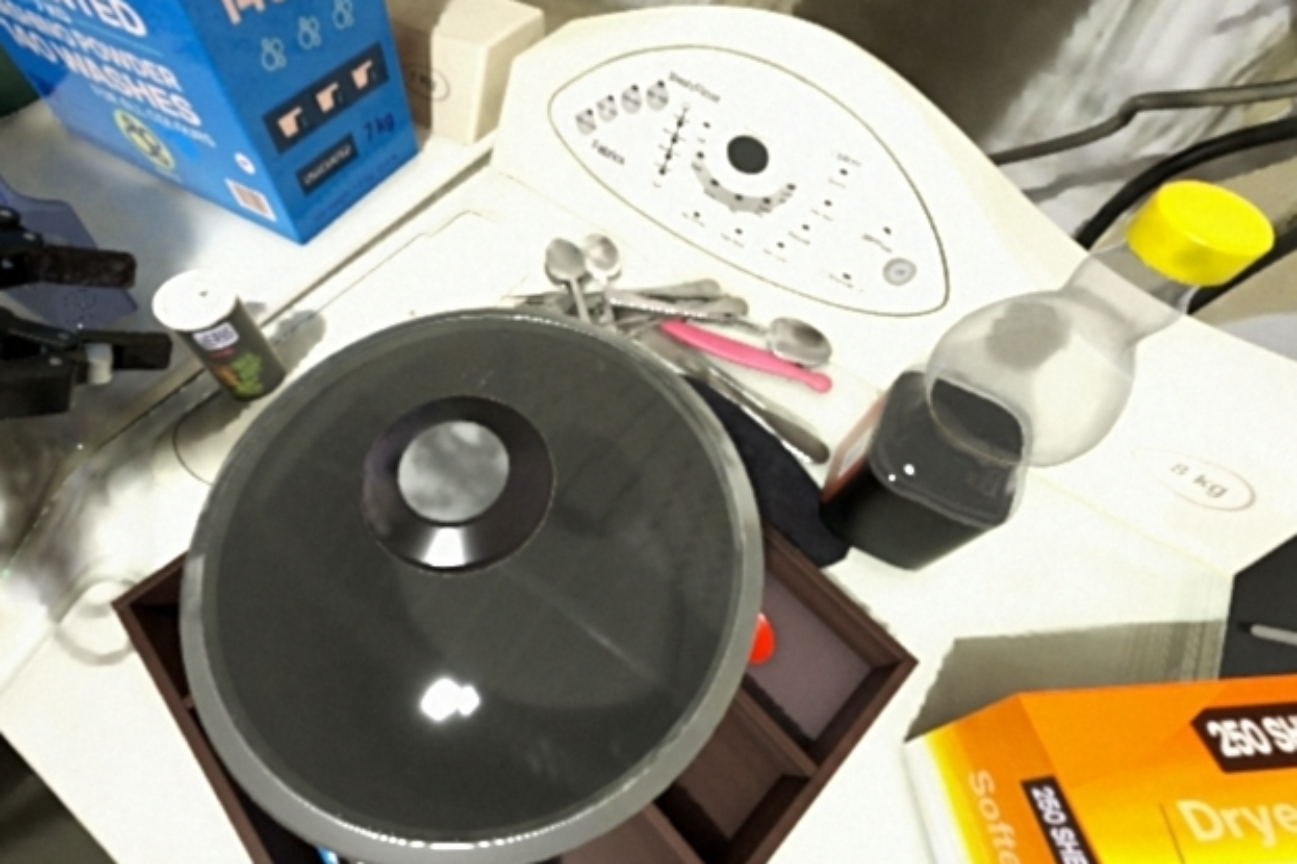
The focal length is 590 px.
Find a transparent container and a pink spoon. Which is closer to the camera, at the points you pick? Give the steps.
Transparent container: pixel (983, 409), depth ≈ 26.6 cm
Pink spoon: pixel (821, 379), depth ≈ 45.1 cm
Compare the depths: 26.6 < 45.1
Answer: transparent container
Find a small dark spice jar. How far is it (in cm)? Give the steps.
Pixel: (198, 313)
Edge pixels: (195, 359), (249, 311)
Apparent size = √((249 − 195)² + (359 − 311)²) = 72 px
Real size ≈ 4.4 cm
Distance from the camera = focal length × real size ÷ apparent size = 590 × 4.4 ÷ 72 = 36.1 cm
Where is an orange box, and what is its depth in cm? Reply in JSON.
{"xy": [1052, 854], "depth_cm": 23.5}
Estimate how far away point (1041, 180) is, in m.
0.655
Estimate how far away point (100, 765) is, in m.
0.360
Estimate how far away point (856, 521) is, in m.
0.362
